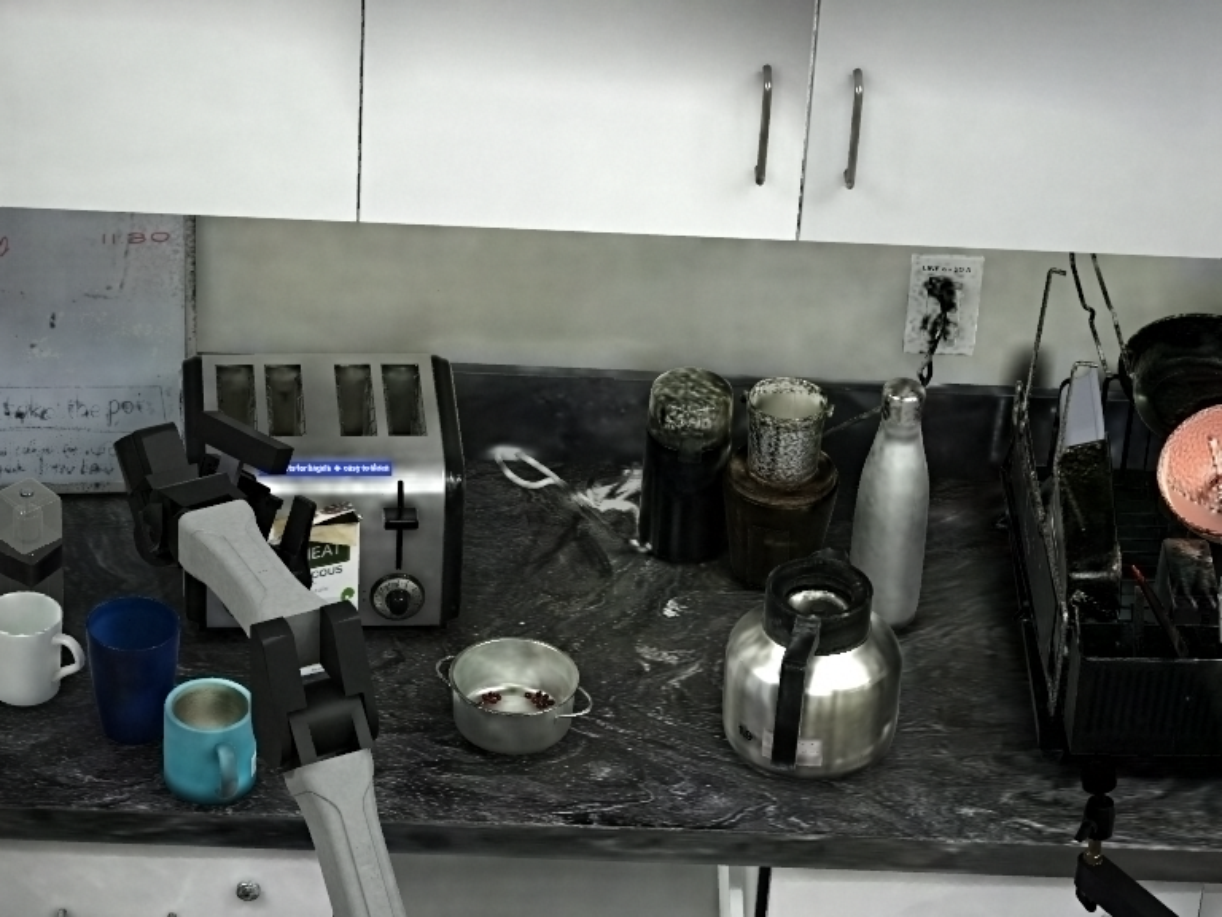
Operator: how wide would u say the silver coffee carafe at <847, 701> is
[cm]
Robot: 16
